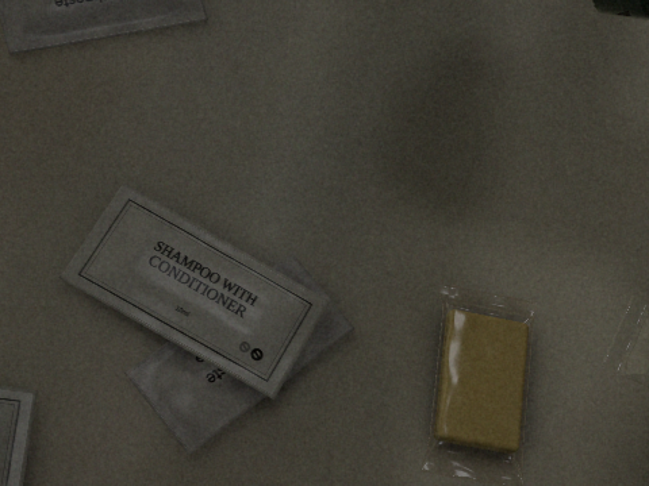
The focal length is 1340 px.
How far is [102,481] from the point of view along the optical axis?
0.490 metres

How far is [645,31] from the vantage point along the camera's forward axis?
609mm

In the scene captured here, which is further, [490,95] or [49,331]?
[490,95]

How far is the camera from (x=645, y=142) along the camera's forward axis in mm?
590

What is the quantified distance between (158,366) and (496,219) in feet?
0.510

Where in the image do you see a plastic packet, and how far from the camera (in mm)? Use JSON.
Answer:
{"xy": [457, 438], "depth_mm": 516}

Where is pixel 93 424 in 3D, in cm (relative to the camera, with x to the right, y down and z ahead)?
(-8.5, 6.7, 49.6)

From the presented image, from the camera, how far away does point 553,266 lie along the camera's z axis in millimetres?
560

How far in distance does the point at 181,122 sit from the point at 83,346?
10.2cm

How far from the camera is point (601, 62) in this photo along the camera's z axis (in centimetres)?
59.8

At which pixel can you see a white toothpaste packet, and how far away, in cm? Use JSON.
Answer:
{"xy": [180, 397], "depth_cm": 50.5}

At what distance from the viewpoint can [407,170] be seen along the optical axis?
1.835ft

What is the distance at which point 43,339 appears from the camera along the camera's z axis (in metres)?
0.503

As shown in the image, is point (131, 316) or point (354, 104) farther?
point (354, 104)

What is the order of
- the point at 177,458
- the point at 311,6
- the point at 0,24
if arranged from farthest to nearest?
1. the point at 311,6
2. the point at 0,24
3. the point at 177,458

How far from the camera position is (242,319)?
0.514 meters

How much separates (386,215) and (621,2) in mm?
287

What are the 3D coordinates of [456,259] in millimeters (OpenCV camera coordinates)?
(54, 7, 551)

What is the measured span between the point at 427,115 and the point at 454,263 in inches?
2.62
